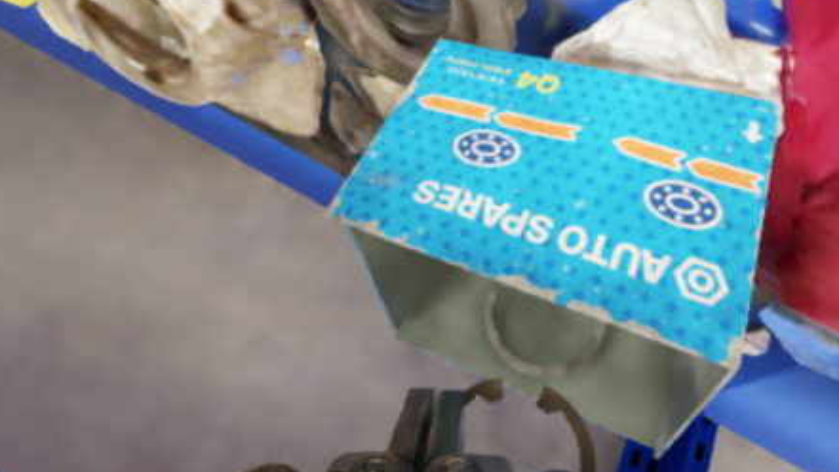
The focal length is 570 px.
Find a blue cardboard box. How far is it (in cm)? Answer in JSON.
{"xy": [604, 214], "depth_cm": 20.1}
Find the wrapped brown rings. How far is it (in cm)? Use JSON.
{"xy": [231, 25], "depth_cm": 29.3}
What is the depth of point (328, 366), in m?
0.577
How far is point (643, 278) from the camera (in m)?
0.186
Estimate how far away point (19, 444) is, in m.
0.487
